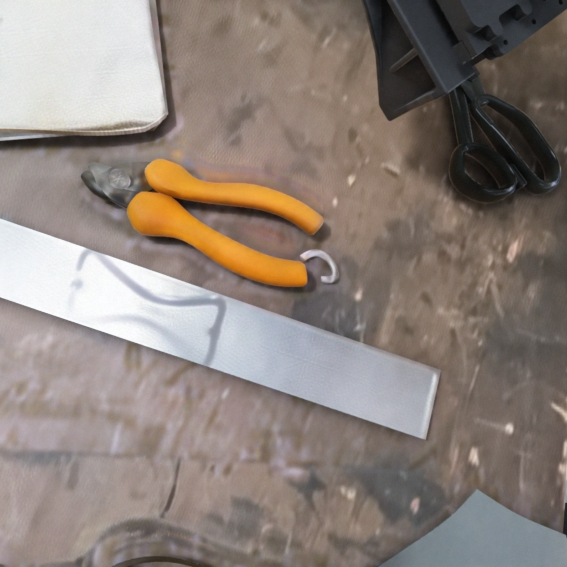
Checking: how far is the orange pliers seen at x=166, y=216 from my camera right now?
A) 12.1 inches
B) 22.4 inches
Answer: A
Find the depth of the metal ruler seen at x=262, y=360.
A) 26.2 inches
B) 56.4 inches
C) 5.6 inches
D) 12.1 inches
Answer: D
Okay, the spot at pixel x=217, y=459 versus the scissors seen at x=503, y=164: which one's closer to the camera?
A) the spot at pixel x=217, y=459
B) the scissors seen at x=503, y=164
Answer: A
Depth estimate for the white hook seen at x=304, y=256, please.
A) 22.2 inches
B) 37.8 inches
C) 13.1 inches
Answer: C
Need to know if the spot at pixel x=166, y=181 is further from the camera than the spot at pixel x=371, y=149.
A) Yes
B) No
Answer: B
